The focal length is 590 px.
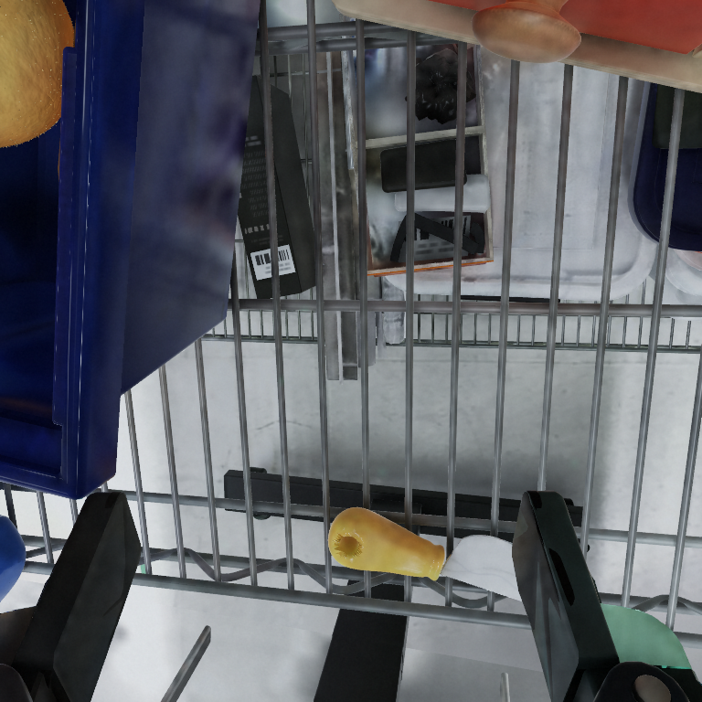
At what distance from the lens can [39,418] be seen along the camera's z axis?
0.492ft

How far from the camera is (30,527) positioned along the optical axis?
1.257 meters

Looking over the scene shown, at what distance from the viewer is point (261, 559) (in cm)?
32.7

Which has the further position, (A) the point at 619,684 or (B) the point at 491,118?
(B) the point at 491,118

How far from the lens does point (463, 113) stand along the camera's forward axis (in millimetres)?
233

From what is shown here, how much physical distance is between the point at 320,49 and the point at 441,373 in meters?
0.786

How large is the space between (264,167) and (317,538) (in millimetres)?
719

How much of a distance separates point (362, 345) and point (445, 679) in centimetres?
111.4

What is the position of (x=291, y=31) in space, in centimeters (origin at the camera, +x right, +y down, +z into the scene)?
(-2.5, -13.1, 24.1)

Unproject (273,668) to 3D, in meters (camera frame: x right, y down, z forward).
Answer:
(-0.161, 0.662, 1.224)

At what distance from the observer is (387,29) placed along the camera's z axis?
0.235 meters

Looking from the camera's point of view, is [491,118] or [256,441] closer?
[491,118]

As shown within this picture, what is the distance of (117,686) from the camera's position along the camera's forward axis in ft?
4.319

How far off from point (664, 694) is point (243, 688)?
1371mm

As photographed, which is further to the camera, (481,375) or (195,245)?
(481,375)

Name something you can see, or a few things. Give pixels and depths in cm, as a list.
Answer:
- toy knife (372,547): 26.7 cm

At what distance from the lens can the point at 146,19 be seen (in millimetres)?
144

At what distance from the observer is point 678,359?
36.74 inches
